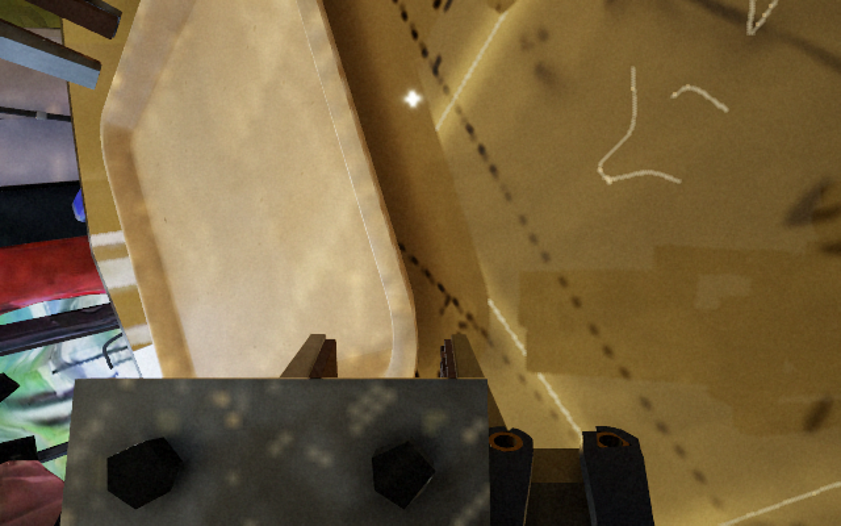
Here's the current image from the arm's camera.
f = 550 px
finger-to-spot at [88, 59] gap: 27.2 cm
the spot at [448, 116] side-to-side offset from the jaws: right by 1.8 cm
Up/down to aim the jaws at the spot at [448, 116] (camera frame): up
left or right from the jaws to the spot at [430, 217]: right
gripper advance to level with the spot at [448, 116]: 2.8 cm
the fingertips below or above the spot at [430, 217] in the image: below
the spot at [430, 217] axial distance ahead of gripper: 3.4 cm
